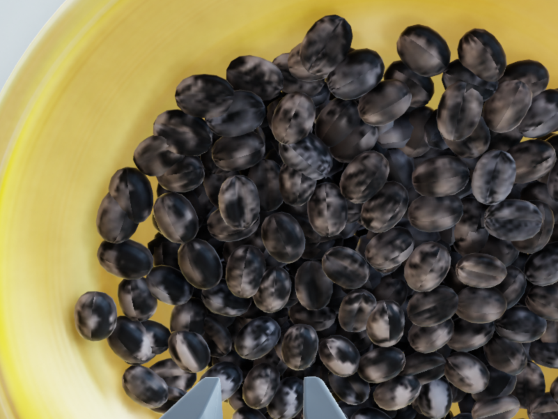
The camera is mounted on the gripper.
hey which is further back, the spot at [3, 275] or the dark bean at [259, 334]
dark bean at [259, 334]
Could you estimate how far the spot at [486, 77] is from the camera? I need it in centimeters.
11.0
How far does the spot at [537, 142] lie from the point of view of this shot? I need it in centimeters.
11.6
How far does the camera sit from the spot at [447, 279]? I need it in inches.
5.1
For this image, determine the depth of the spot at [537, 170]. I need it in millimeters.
116
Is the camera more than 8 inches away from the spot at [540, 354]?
Nope
